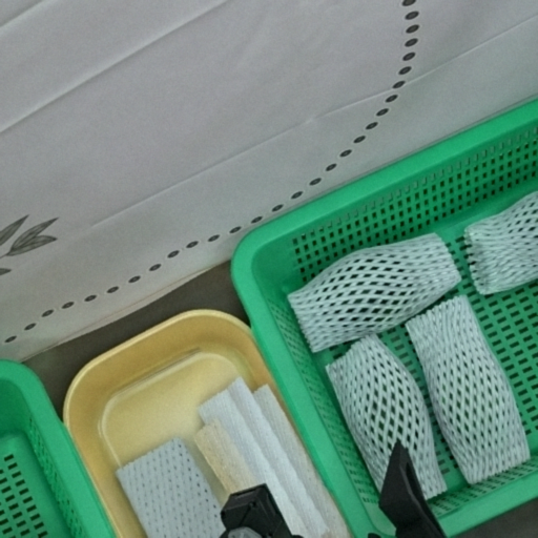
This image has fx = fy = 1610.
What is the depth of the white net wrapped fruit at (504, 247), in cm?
129.6
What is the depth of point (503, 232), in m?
1.251
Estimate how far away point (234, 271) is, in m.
1.202
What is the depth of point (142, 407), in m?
1.281
